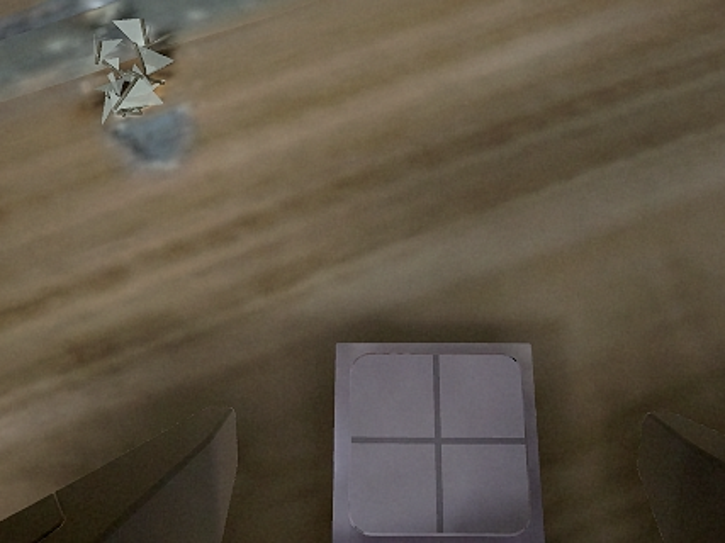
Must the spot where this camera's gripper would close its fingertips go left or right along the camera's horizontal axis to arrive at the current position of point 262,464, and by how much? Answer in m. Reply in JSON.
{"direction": "left", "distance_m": 0.030}

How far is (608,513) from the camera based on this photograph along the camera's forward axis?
121 mm

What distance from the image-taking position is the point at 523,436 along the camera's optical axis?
0.102 metres

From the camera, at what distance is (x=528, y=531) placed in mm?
103

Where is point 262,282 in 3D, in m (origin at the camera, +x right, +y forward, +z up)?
(-0.020, 0.135, -0.002)

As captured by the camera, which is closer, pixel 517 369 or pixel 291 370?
pixel 517 369

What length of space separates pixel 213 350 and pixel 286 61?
6.5 centimetres

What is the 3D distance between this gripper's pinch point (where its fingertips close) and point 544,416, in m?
0.028

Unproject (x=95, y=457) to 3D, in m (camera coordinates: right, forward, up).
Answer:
(-0.049, 0.126, -0.034)

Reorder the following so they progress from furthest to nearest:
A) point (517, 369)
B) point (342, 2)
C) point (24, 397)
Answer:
point (342, 2), point (24, 397), point (517, 369)

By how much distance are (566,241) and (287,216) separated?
0.183 ft

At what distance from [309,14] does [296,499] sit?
0.103 meters

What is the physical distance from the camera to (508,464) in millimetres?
101

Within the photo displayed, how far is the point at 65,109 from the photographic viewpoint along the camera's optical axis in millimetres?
148

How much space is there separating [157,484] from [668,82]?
0.130 m

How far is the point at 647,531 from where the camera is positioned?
12.0 cm

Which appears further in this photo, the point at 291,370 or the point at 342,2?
the point at 342,2

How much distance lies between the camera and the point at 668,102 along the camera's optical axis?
0.145 meters

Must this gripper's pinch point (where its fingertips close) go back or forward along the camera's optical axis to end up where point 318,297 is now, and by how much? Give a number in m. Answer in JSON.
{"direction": "forward", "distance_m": 0.025}

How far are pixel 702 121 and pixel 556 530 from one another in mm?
88

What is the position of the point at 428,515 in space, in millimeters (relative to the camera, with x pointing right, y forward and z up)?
(10, 99, -35)

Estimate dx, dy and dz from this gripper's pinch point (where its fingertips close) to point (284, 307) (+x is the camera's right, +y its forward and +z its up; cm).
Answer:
(-2.7, 2.5, 2.0)

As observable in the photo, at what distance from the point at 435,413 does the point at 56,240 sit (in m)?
0.085

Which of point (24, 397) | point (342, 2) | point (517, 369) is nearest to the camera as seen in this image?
point (517, 369)

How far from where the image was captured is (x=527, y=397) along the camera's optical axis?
0.108 m

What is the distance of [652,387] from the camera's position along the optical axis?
0.128 metres

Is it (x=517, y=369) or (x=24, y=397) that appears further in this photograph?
(x=24, y=397)
